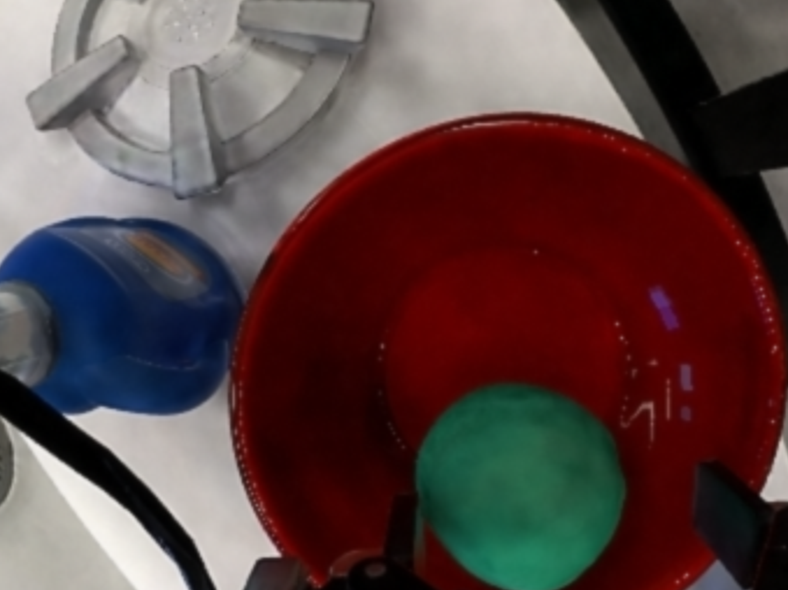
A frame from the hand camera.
Operator: In the end effector frame, what up/down move lines me up with the spot at (563, 73) in centimetres? A rough figure will do. Use signs: + is down.
Robot: -14
Operator: How far forward, along the gripper's axis, is the spot at (563, 73) from the tips of the jaws in centimetres? A rough figure will do.
Robot: 7
Operator: Aligning with the spot at (163, 29). Lateral correction? Vertical correction in centimetres? A rough figure will do. Count right and down as positive.
Robot: -14, -16
Operator: Test item: indicate whether the spot at (563, 73) is located left or right of the gripper.
Robot: right
Operator: Project the fingertip-to-spot at (163, 29) vector onto the approach axis: how long is it in centimetres? A rough figure will do.
Robot: 5
